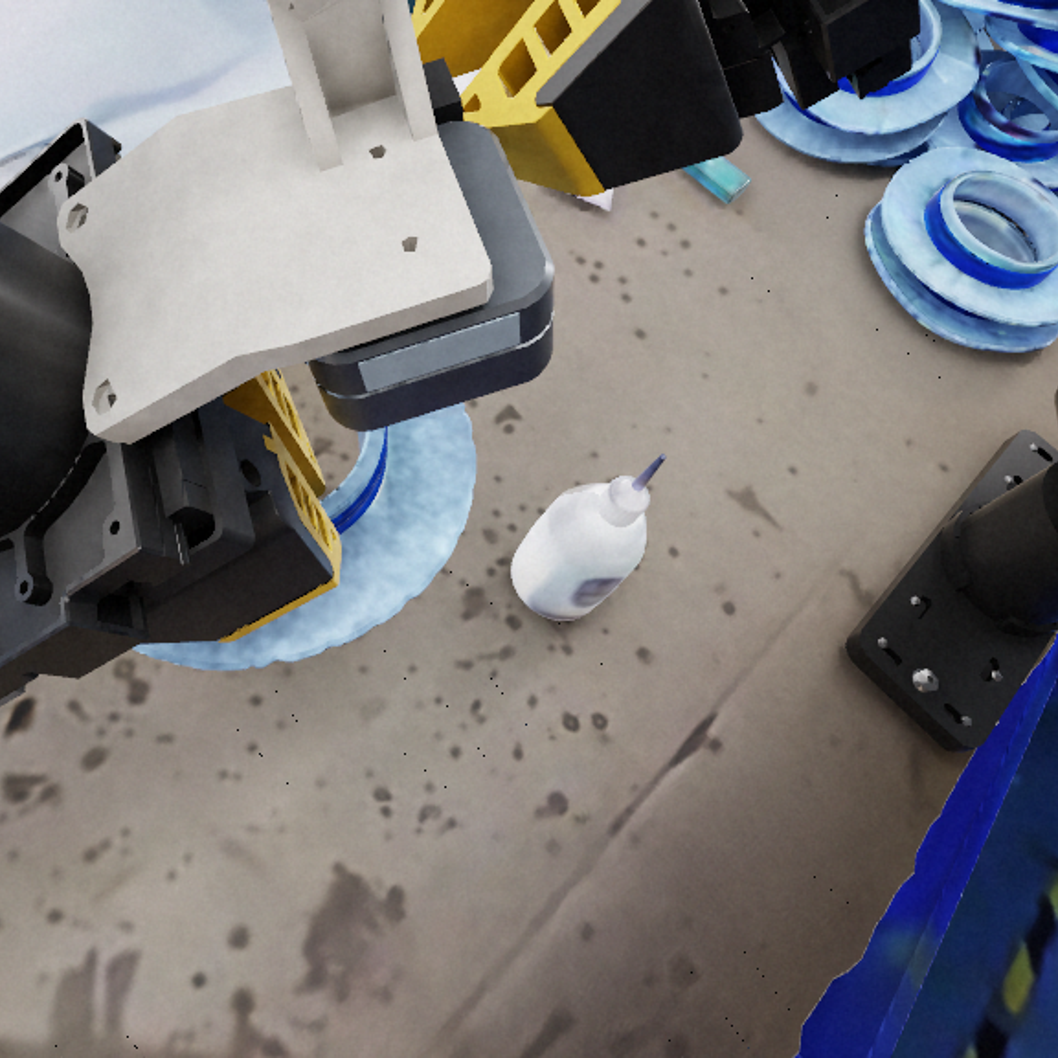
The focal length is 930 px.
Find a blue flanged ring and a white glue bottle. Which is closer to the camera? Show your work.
Blue flanged ring: at (915, 215), depth ≈ 56.3 cm
White glue bottle: at (575, 551), depth ≈ 37.0 cm
Compare the depths: 37.0 < 56.3
Closer: white glue bottle
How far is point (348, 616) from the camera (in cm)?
25.7
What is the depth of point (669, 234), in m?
0.550
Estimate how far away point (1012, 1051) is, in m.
1.190
